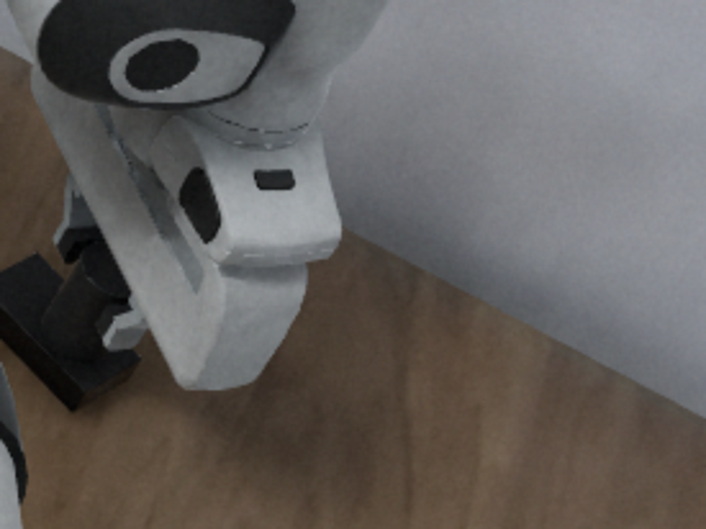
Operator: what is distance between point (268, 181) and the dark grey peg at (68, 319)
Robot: 0.17 m
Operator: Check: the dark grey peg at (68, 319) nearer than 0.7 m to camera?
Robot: nope
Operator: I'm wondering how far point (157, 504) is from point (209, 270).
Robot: 0.17 m
